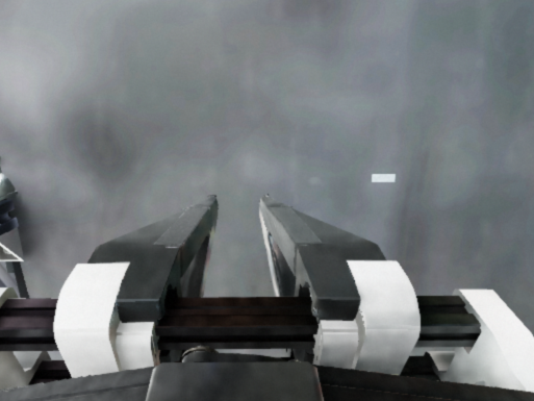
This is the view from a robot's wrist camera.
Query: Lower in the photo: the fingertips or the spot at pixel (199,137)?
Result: the fingertips
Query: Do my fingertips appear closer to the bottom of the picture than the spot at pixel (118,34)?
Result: yes
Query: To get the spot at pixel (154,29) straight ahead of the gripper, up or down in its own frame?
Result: up
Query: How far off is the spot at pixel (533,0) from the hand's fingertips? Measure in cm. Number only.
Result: 23.3
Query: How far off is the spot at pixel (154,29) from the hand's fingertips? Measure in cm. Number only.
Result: 13.0
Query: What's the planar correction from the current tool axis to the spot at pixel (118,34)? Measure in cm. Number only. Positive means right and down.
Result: (-7.7, -7.8)
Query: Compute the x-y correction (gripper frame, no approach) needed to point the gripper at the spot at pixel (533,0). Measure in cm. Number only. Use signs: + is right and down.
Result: (18.9, -9.7)
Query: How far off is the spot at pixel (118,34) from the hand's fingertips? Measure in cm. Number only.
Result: 13.9
